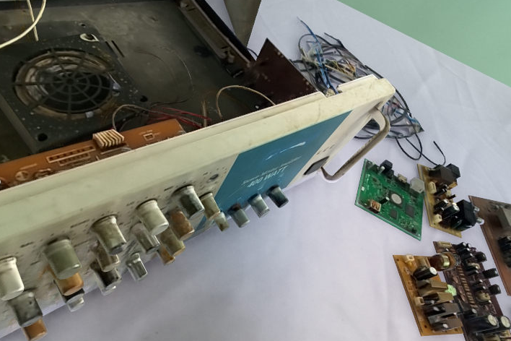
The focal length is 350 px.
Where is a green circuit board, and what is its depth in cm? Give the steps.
Pixel: (389, 196)
Edges: (360, 177), (422, 211)
Apparent span = √((422 − 360)² + (211 − 177)²) = 71 px
Actual span ≈ 10.0 cm
Depth = focal length × actual span / apparent span = 350 × 10.0 / 71 = 49.3 cm
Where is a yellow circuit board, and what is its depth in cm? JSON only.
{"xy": [437, 218], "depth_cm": 47.0}
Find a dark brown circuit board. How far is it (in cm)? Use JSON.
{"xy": [486, 324], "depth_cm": 38.5}
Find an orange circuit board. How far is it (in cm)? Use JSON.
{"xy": [431, 308], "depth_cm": 38.7}
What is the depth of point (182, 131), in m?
0.268
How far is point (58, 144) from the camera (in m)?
0.317
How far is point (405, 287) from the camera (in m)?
0.404
